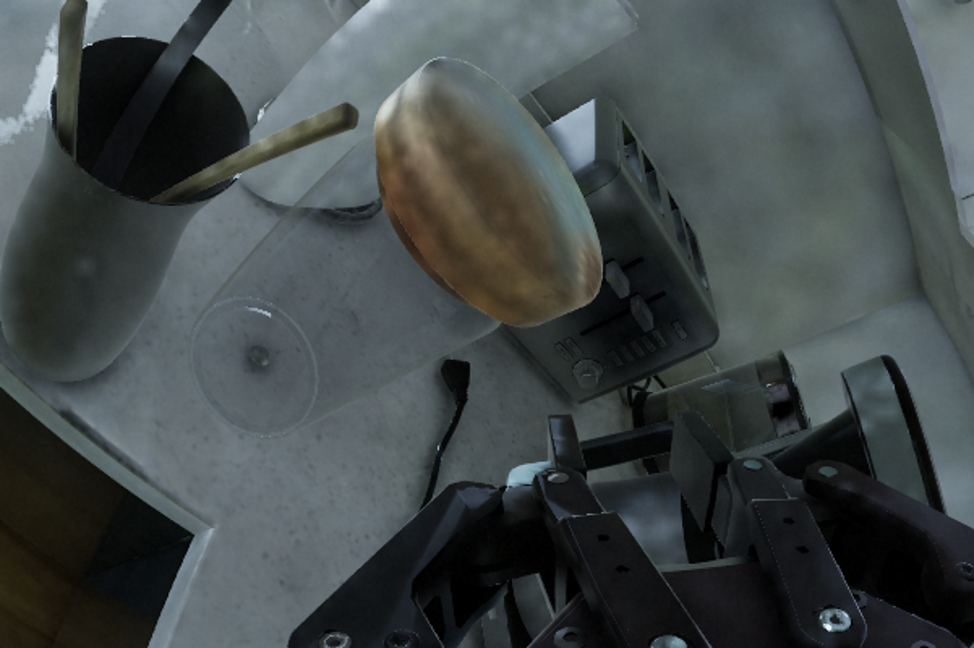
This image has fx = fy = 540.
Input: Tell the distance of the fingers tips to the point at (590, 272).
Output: 0.087 m.
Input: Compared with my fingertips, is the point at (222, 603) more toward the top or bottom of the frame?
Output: The point at (222, 603) is nearer the bottom of the frame than the fingertips.
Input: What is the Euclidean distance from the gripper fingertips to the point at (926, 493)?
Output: Around 0.205 m to the point at (926, 493).
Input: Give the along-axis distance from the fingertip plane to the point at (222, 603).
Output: 0.047 m ahead.
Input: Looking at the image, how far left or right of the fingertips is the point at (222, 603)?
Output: About 0.193 m to the left.
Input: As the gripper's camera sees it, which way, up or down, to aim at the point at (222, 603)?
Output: Head down to aim at the point at (222, 603).
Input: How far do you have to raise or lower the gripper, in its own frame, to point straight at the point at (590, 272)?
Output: Go 0.043 m up.
